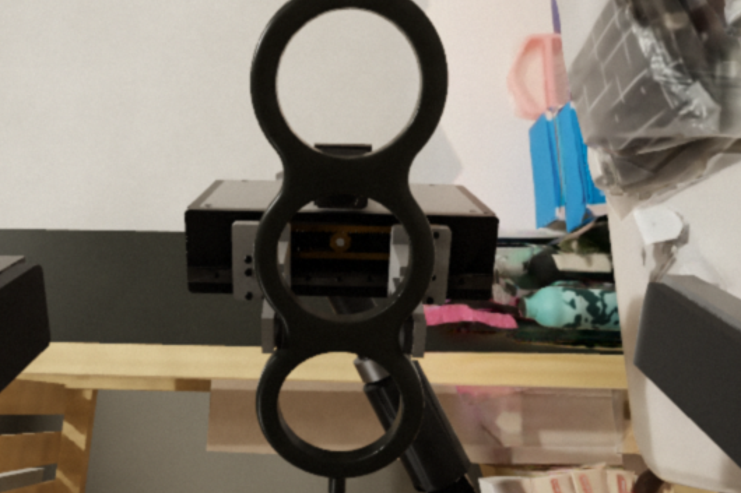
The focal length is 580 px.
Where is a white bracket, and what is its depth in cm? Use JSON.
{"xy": [657, 256], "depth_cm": 54.5}
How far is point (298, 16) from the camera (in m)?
0.169
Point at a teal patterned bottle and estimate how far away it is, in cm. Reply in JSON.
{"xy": [558, 314], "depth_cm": 87.2}
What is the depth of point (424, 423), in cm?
46.4
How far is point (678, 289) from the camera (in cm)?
7.5
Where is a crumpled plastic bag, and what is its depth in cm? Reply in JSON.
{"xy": [662, 50], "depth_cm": 42.2}
